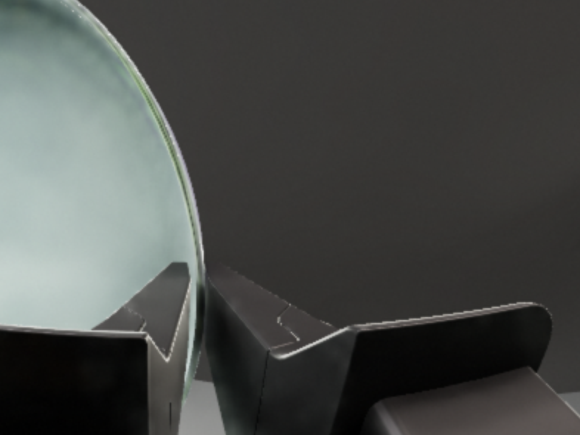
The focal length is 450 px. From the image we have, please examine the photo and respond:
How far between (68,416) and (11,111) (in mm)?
111

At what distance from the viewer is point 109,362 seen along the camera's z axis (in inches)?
1.38

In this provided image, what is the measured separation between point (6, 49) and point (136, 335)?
4.70 inches

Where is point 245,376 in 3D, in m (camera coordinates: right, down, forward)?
(-0.006, 0.026, 0.071)

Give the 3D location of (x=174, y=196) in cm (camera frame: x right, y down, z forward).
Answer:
(-2.9, -0.5, 11.3)

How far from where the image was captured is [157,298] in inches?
3.08

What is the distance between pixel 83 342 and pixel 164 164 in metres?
0.083

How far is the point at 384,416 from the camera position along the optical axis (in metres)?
0.042

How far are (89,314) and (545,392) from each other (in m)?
0.119

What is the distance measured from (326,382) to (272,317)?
29 mm

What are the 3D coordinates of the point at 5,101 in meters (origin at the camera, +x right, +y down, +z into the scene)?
(-0.085, -0.035, 0.112)

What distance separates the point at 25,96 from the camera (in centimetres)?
11.2

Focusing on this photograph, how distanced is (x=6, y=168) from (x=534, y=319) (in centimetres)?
13.6

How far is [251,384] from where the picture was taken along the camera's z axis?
69 millimetres

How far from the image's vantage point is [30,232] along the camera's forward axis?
0.393ft

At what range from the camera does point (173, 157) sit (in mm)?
90

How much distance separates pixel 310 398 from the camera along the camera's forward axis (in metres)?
0.049

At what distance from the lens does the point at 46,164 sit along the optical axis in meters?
0.115
